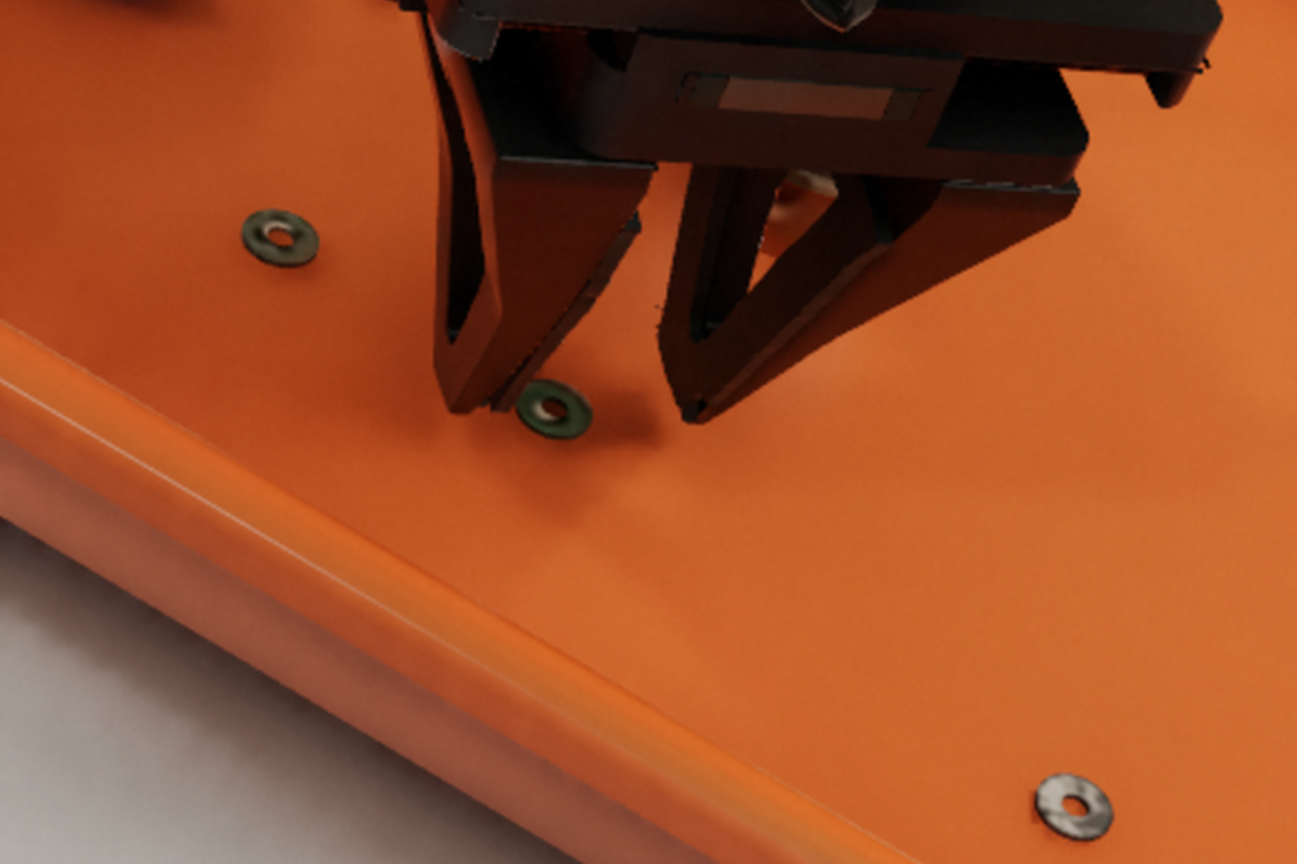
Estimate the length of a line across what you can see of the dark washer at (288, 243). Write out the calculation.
Actual span ≈ 1.1 cm
Edge pixels: (245, 221), (314, 256)
Span in the image = √((314 − 245)² + (256 − 221)²) = 77 px
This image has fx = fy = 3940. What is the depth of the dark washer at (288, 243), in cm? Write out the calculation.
Distance = focal length × actual span / span in the image = 3940 × 1.1 / 77 = 56.3 cm
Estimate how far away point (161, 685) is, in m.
0.51
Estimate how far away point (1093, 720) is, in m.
0.56
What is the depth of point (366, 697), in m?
0.50
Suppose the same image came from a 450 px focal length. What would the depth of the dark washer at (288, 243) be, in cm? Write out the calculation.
Distance = focal length × actual span / span in the image = 450 × 1.1 / 77 = 6.4 cm
